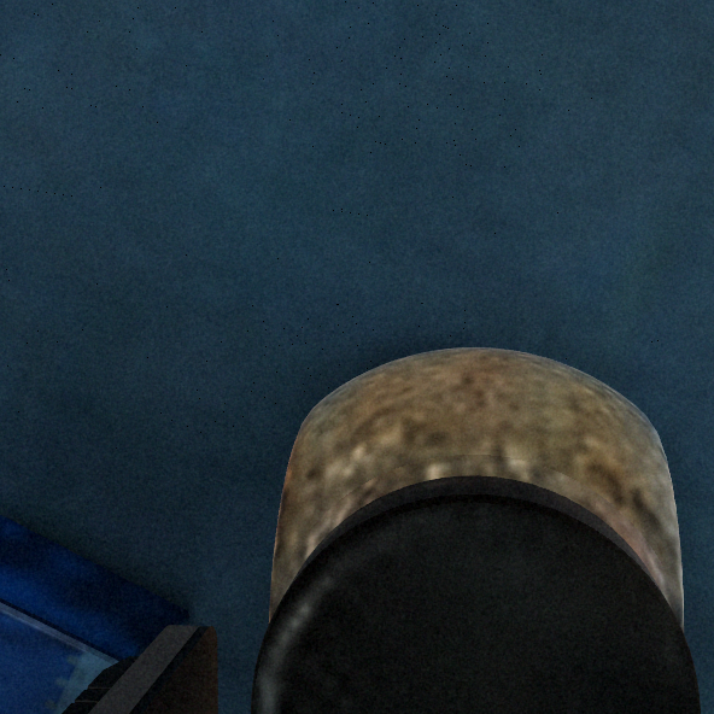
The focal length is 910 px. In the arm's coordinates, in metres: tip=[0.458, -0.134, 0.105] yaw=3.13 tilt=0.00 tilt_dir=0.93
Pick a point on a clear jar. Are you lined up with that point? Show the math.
Clear jar: at (405, 440)
Going straight down, the gripper lands at: (477, 540)
Gap right in the picture: about -0.011 m
Gap up in the picture: about 0.038 m
Picture right, in the arm's axes = (cos(yaw), sin(yaw)) = (cos(3.13), sin(3.13)) = (-1.000, 0.012)
Picture up, in the arm's axes = (-sin(yaw), cos(yaw)) = (-0.012, -1.000)
Move = gap right * picture right + gap up * picture up = -0.011 * (-1.000, 0.012) + 0.038 * (-0.012, -1.000) = (0.011, -0.038) m
Target = tip + move = (0.458, -0.134) + (0.011, -0.038) = (0.469, -0.172) m
Length of the move = sqrt(0.011^2 + (-0.038)^2) = 0.040 m
Lined up (within 0.02 m)? 0.040 >= 0.02, so no
